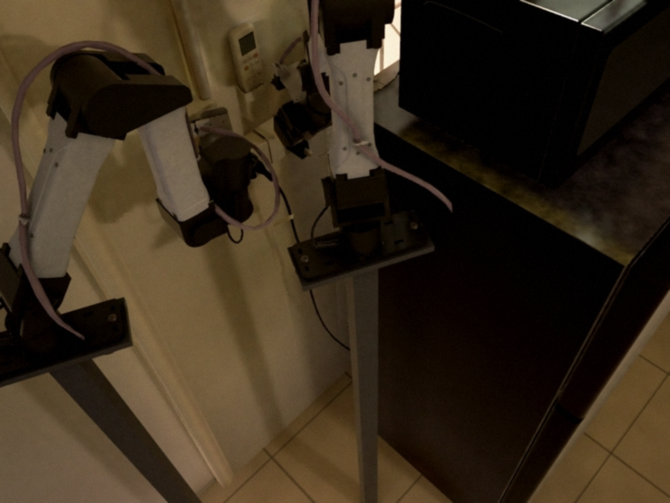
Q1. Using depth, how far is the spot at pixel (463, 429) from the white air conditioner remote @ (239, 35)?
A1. 104.9 cm.

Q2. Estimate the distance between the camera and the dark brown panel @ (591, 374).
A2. 96.6 cm.

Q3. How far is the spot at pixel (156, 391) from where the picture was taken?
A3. 145.2 cm.

